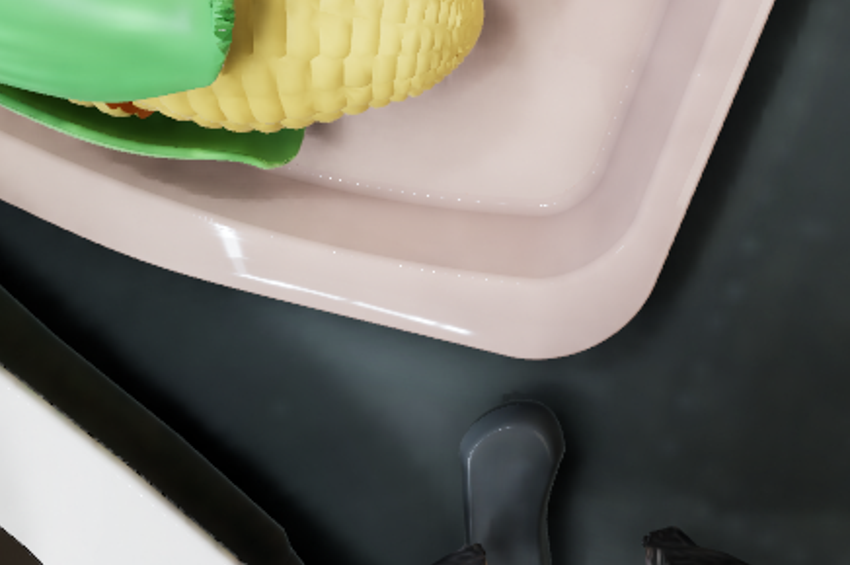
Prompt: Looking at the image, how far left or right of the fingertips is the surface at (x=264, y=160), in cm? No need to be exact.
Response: left 4 centimeters

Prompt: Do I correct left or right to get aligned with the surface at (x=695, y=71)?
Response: right

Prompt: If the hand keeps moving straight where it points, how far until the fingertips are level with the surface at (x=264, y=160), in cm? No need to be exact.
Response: 1 centimeter

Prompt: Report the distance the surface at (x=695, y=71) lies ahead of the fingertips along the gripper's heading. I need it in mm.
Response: 8 millimeters

